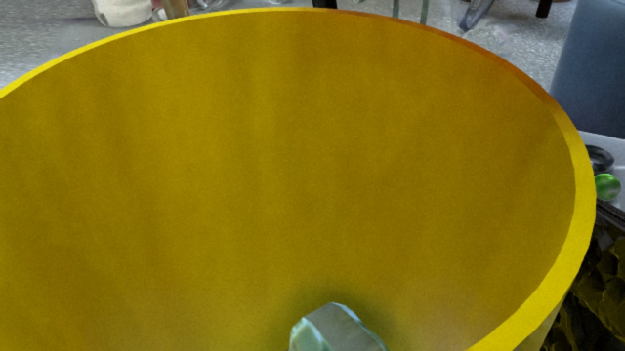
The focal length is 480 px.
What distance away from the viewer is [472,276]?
98 millimetres

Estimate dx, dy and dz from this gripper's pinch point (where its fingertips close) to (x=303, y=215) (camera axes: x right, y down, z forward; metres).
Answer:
(0.006, 0.006, 0.045)

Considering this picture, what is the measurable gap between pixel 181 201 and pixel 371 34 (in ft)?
0.192

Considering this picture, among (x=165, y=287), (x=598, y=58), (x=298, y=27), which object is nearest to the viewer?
(x=298, y=27)

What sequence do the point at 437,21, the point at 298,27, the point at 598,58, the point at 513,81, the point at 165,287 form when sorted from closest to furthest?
the point at 513,81 → the point at 298,27 → the point at 165,287 → the point at 598,58 → the point at 437,21

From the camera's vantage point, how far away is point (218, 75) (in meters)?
0.101

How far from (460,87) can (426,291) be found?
0.058 metres

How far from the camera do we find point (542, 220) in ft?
0.214

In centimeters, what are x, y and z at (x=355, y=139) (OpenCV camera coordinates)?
(1.0, -0.8, 11.0)

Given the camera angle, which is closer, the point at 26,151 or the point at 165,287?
the point at 26,151

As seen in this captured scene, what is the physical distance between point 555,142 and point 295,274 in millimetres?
98

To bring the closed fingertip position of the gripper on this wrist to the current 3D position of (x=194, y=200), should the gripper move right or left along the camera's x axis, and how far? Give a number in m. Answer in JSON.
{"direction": "left", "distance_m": 0.021}

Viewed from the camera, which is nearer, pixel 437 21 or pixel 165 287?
pixel 165 287

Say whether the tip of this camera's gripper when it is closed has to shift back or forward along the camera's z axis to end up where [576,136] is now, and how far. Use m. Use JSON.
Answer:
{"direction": "back", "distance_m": 0.026}

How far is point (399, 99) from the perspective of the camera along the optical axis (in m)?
0.097

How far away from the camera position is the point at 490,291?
8.9cm

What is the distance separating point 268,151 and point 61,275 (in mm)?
52

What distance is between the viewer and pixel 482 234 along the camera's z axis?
3.55 inches

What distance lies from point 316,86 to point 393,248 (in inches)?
1.88

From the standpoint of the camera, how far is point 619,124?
88.5 centimetres

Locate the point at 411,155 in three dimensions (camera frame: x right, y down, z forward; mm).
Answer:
(21, -4, 103)

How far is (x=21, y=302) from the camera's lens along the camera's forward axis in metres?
0.073

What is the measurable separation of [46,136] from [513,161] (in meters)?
0.077

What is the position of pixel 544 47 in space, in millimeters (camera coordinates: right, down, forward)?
(626, -347, 1287)

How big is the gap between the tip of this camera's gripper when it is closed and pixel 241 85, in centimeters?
3.2

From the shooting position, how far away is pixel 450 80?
0.281ft

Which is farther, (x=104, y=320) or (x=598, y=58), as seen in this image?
(x=598, y=58)
